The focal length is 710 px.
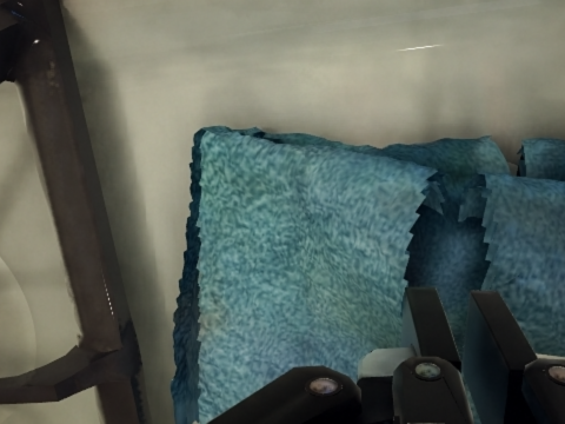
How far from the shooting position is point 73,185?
0.234 meters

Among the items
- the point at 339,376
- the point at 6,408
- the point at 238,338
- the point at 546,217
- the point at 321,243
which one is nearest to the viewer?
the point at 339,376

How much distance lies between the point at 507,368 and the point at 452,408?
24 millimetres

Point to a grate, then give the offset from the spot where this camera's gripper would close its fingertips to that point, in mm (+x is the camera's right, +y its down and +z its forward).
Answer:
(111, 353), offset (-99, 22, 81)

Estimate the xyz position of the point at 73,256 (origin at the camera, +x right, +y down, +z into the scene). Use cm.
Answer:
(-7.0, 1.5, 24.2)

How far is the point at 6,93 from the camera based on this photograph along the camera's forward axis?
0.880 feet

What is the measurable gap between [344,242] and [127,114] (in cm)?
10.4

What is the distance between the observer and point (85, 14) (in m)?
0.233

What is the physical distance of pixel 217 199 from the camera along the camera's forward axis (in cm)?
23.4

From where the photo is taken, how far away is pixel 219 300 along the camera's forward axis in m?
0.242

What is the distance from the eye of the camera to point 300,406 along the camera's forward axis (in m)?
0.112

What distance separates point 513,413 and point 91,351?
163mm

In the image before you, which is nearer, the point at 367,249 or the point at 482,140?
the point at 367,249

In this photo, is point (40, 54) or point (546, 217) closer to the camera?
point (546, 217)

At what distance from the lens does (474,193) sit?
8.34 inches

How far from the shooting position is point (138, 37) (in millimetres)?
243

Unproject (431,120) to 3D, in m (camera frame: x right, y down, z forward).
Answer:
(0.052, -0.032, 0.249)

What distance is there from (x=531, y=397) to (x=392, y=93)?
0.483 feet
